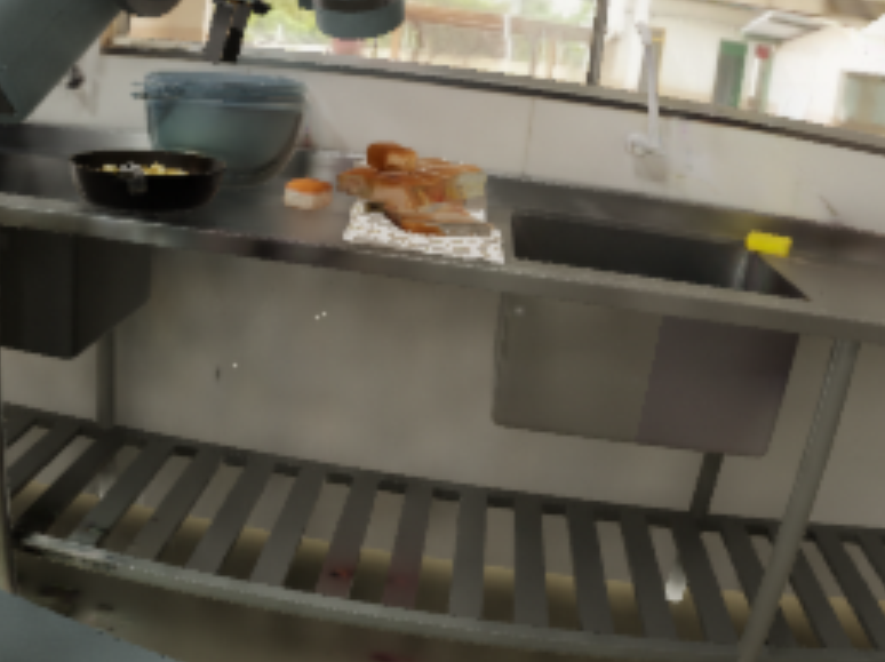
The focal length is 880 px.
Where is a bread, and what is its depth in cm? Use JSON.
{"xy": [416, 221], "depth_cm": 145.0}
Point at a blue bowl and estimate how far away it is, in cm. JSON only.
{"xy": [265, 121], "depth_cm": 158.2}
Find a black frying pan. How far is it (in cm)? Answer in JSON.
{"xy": [193, 193], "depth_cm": 139.2}
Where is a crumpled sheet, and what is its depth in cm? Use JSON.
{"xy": [365, 214], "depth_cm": 152.1}
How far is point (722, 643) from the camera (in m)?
1.49
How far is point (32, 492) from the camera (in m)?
2.15
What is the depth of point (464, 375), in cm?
196.6
